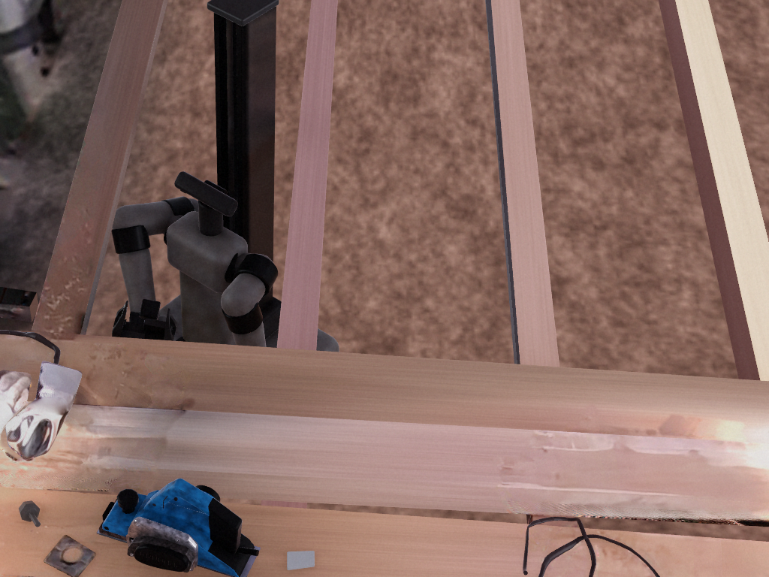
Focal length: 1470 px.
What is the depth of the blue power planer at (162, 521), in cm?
264.2
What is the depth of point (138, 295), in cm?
366.3
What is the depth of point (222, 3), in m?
3.31
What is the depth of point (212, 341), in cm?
384.8
